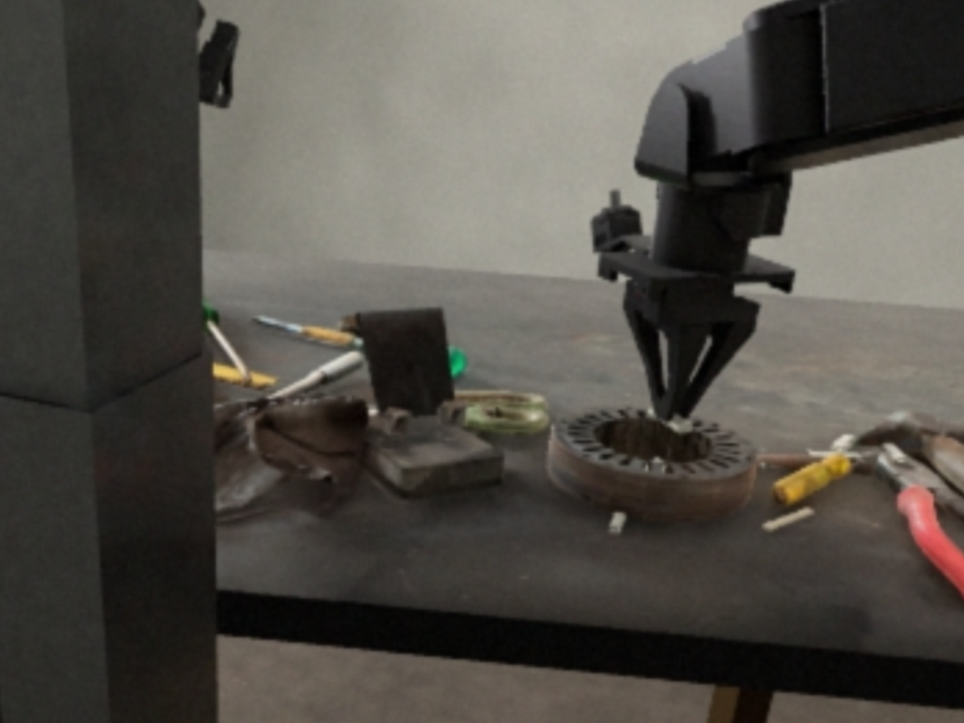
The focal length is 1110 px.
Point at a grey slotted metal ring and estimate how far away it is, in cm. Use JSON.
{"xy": [583, 469], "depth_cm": 67.4}
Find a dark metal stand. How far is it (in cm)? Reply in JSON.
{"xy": [400, 358], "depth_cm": 70.1}
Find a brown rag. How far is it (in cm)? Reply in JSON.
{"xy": [311, 450], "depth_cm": 67.6}
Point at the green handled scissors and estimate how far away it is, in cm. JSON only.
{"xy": [488, 405], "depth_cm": 80.4}
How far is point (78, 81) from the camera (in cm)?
29.7
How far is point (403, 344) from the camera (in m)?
0.702
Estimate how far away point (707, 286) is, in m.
0.635
